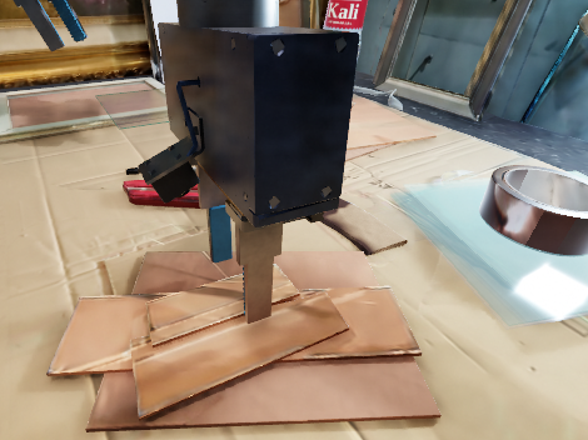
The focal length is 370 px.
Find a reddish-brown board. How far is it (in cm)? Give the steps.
Location: (249, 398)
Edge pixels: (261, 369), (263, 424)
Size in pixels = √((263 − 261)² + (424 − 369)²) = 55 px
Physical size ≈ 3.3 cm
Distance from the camera = focal length × physical size ÷ size in pixels = 370 × 3.3 ÷ 55 = 22.2 cm
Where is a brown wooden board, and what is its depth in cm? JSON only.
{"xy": [94, 318], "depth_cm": 26.0}
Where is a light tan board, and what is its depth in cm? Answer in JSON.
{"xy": [204, 306], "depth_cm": 26.5}
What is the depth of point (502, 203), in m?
0.343
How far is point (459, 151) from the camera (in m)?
0.547
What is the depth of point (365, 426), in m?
0.211
